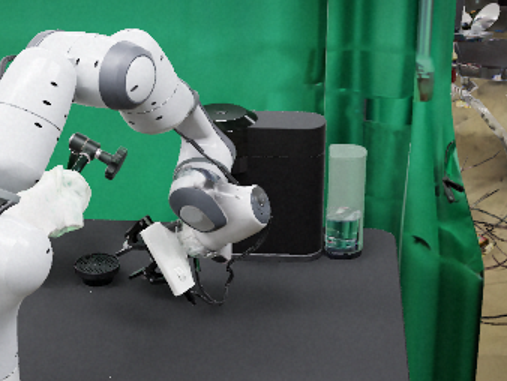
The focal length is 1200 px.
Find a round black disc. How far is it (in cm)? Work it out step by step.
Position in the image: (101, 269)
Opposite edges: (75, 270), (120, 270)
Span in the image = 120 - 75 = 45 px
Physical span ≈ 8.7 cm
Distance from the camera = focal length · physical span / span in the image = 1200 · 8.7 / 45 = 232.0 cm
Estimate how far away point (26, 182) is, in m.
1.674
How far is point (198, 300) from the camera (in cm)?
230.7
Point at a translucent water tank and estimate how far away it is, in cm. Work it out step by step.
Position in the image: (341, 183)
Opposite edges: (343, 253), (348, 144)
Span in the image = √((348 - 343)² + (253 - 144)²) = 109 px
Physical span ≈ 22.6 cm
Distance from the camera = focal length · physical span / span in the image = 1200 · 22.6 / 109 = 248.8 cm
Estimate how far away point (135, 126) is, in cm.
194.2
